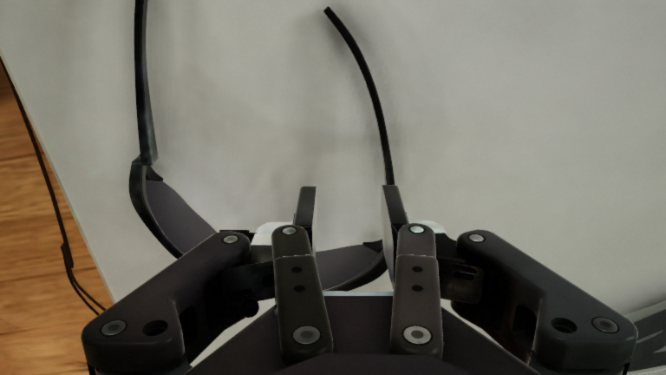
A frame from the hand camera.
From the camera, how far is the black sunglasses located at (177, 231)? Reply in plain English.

27.3 centimeters.

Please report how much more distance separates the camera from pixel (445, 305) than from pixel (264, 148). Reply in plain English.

Depth difference is 4.3 centimeters.

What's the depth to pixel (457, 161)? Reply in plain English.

Looks like 27.7 centimeters.

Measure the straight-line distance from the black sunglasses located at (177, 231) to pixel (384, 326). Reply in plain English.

Somewhere around 16.9 centimeters.

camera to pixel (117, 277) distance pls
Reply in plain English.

That's 31.1 centimeters.

